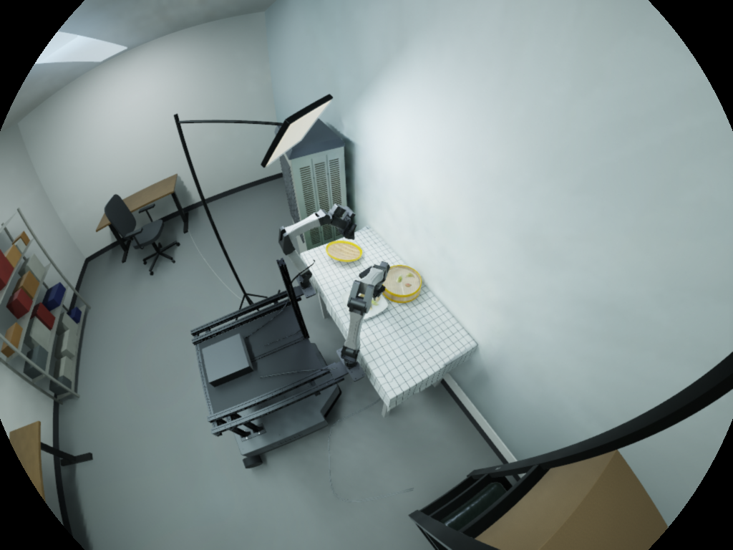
Operator: If I drew a straight line from the round steamer basket at pixel (401, 300) to point (334, 476), how long would it be in m? Answer in JSON.
Robot: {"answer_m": 1.33}
Operator: If I drew a straight line from point (404, 432) to the round woven bamboo tray at pixel (347, 253), how long would it be in m? Answer in JSON.
Robot: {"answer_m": 1.38}
Operator: If I drew a straight line from the checked tablecloth at pixel (416, 335) to point (513, 515), how long would it be in m? Answer in JSON.
Robot: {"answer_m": 1.06}
Operator: If I drew a straight line from point (356, 529) to point (398, 316), how long would it be in m? Answer in JSON.
Robot: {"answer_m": 1.51}
Operator: If I drew a straight line from point (290, 534) to point (275, 536), how long would it be in m? Answer in JSON.
Robot: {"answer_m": 0.12}
Operator: Can you see whether the round steamer basket at pixel (401, 300) or the round woven bamboo tray at pixel (347, 253) is farther from the camera? Answer in JSON.
Robot: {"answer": "round woven bamboo tray"}
Operator: If I'm looking through this camera, how far away is the checked tablecloth at pixel (416, 335) in m? Answer in JSON.
Robot: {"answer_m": 1.48}
Operator: From where the camera stands, is point (275, 536) or point (513, 515) closer? Answer in JSON.
Robot: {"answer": "point (513, 515)"}
